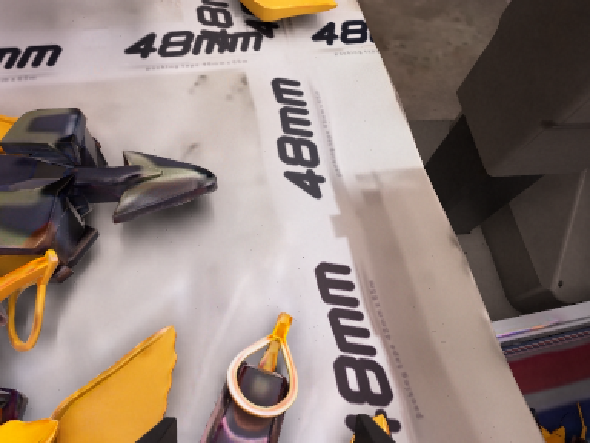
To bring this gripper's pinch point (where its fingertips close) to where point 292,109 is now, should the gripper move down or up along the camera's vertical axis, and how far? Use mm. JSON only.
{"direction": "up", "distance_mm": 139}

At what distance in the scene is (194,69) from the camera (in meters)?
0.284

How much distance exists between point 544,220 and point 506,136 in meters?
0.269

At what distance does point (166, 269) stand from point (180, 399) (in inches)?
2.75

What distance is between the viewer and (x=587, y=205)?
64.6cm

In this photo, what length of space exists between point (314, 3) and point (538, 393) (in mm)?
1020

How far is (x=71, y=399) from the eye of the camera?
167 mm

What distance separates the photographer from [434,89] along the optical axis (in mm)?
1326

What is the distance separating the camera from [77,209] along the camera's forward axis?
0.206 metres

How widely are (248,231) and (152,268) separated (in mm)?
60

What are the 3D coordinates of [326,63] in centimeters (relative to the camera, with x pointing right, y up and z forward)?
(2.5, 12.6, 30.1)

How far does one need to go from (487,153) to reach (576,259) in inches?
11.36

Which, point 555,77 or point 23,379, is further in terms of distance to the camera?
point 555,77

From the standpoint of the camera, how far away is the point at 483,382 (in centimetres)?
21.1

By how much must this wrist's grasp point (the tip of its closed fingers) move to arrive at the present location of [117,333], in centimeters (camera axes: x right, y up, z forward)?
(-8.8, -0.3, 10.0)

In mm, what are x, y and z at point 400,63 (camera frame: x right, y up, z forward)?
(377, 566, 1363)

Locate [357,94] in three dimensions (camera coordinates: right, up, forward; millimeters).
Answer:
(47, 98, 291)

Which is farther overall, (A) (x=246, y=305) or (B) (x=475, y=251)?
(B) (x=475, y=251)

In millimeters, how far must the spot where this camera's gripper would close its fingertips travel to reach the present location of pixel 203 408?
105

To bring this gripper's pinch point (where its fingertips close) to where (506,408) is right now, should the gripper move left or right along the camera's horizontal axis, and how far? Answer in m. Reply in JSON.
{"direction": "right", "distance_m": 0.122}

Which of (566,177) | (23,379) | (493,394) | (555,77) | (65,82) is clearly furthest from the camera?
(566,177)

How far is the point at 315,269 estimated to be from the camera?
0.228m

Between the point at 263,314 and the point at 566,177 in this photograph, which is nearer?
the point at 263,314

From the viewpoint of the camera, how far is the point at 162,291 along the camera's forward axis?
0.213 m

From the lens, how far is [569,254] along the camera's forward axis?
0.654m

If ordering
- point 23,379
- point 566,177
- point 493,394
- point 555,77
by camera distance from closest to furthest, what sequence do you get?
point 23,379 < point 493,394 < point 555,77 < point 566,177

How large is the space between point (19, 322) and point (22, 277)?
2.21 inches
